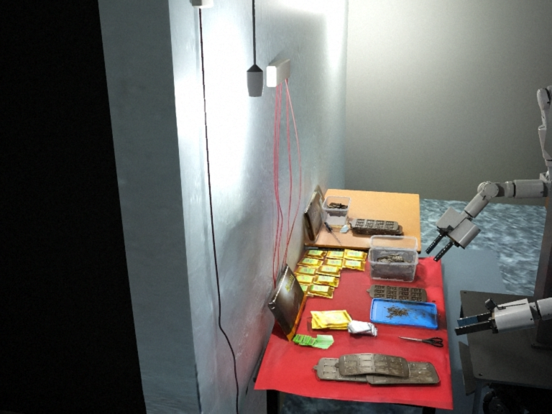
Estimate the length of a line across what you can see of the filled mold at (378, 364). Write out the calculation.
Actual span ≈ 21.9 cm
Opposite edges: (334, 364), (408, 365)
Span in the image = sqrt((408 - 334)^2 + (365 - 364)^2) = 74 px
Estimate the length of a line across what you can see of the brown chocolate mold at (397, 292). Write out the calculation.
Actual span ≈ 22.2 cm
Opposite edges: (366, 290), (426, 295)
Span in the image = sqrt((426 - 366)^2 + (295 - 290)^2) = 60 px
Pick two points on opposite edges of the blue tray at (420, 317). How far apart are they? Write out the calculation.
Actual span ≈ 22.9 cm
Opposite edges: (370, 309), (436, 316)
Span in the image = sqrt((436 - 370)^2 + (316 - 309)^2) = 66 px
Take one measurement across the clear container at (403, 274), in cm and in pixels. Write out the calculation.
Actual span ≈ 17.8 cm
Opposite edges: (369, 263), (416, 266)
Span in the image = sqrt((416 - 369)^2 + (266 - 263)^2) = 47 px
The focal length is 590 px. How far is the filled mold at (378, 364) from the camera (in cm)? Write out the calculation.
Distance = focal length * actual span / span in the image = 590 * 21.9 / 74 = 174.6 cm
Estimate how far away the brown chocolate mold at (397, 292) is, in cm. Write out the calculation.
Distance = focal length * actual span / span in the image = 590 * 22.2 / 60 = 218.3 cm
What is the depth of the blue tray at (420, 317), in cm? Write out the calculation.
Distance = focal length * actual span / span in the image = 590 * 22.9 / 66 = 204.7 cm
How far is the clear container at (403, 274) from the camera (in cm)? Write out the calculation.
Distance = focal length * actual span / span in the image = 590 * 17.8 / 47 = 223.4 cm
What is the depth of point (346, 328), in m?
1.98
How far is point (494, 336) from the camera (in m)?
2.00
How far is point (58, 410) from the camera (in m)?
2.04
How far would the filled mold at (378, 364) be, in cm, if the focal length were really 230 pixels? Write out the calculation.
Distance = focal length * actual span / span in the image = 230 * 21.9 / 74 = 68.1 cm
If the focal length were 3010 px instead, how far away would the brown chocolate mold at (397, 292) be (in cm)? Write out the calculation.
Distance = focal length * actual span / span in the image = 3010 * 22.2 / 60 = 1113.7 cm
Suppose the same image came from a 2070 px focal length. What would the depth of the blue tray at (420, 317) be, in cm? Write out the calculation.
Distance = focal length * actual span / span in the image = 2070 * 22.9 / 66 = 718.2 cm
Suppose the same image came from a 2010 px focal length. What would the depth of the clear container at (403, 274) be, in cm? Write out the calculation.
Distance = focal length * actual span / span in the image = 2010 * 17.8 / 47 = 761.2 cm
